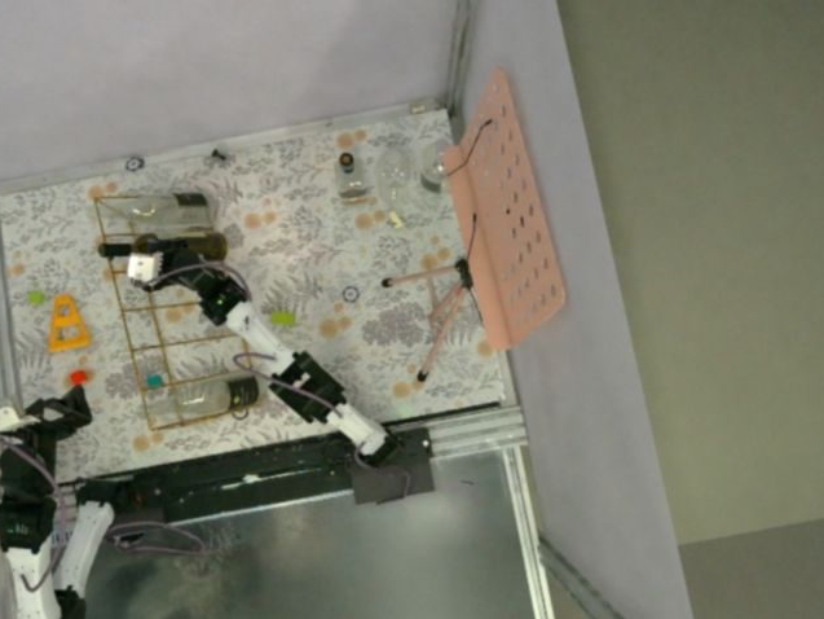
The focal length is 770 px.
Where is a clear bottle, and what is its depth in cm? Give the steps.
Position in the image: (194, 205)
Endpoints: (85, 209), (217, 209)
Size in pixels = 217 - 85 = 132 px
Real size: about 29.9 cm
Depth = focal length * real size / size in pixels = 770 * 29.9 / 132 = 174.4 cm
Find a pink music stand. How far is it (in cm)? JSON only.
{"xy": [474, 219], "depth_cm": 136.5}
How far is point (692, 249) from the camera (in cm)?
254.7
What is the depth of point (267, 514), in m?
1.753
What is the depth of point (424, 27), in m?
1.508
